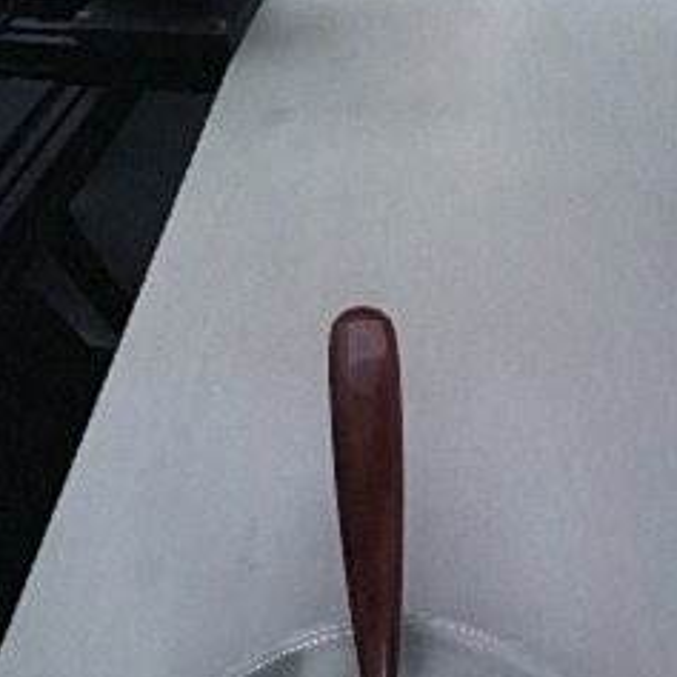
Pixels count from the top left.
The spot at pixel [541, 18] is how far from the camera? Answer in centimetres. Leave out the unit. 36.3
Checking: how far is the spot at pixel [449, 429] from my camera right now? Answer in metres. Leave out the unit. 0.182
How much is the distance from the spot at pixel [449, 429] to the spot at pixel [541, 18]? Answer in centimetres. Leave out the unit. 33.9
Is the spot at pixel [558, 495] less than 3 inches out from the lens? No
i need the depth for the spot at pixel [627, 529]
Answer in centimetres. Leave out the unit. 15.5
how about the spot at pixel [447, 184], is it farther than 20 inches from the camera No
